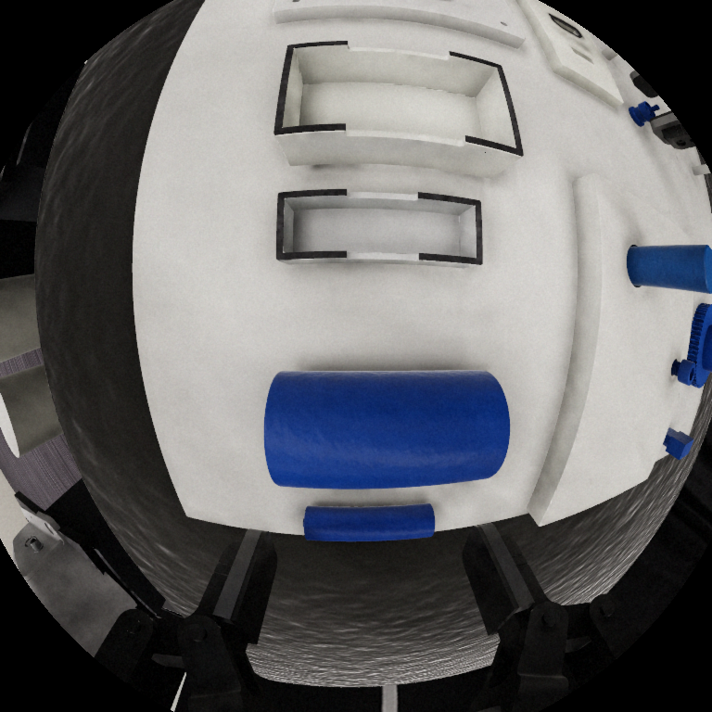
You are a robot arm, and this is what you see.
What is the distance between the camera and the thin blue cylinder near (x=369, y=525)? That's 87 mm.
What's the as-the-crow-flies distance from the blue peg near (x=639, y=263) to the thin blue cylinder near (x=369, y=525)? 139 mm
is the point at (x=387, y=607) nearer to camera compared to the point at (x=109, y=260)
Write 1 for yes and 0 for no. 0
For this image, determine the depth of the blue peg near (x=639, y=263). Depth: 57 mm.
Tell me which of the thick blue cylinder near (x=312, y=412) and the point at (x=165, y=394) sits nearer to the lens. Closer: the thick blue cylinder near (x=312, y=412)
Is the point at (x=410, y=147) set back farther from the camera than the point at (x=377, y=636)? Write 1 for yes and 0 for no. 0
